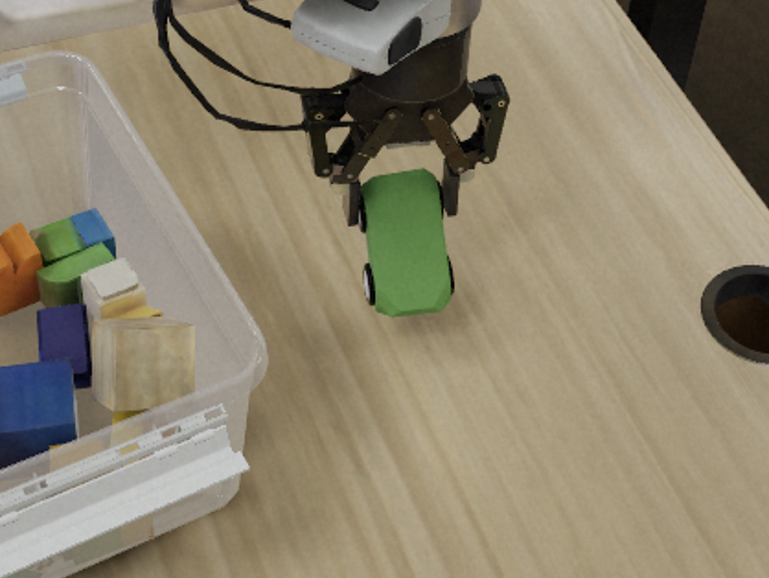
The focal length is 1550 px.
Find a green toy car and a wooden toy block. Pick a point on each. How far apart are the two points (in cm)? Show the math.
Green toy car: pixel (390, 216), depth: about 106.0 cm
Wooden toy block: pixel (133, 350), depth: about 95.6 cm
Gap in the image plane: about 16.3 cm
Depth gap = 106.0 - 95.6 = 10.4 cm
Distance = sqrt(gap in the image plane^2 + depth gap^2) = sqrt(16.3^2 + 10.4^2) = 19.3 cm
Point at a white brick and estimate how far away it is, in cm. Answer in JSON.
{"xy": [126, 293], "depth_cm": 103.6}
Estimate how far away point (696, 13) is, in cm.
184.0
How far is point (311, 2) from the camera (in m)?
0.92
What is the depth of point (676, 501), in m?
1.03
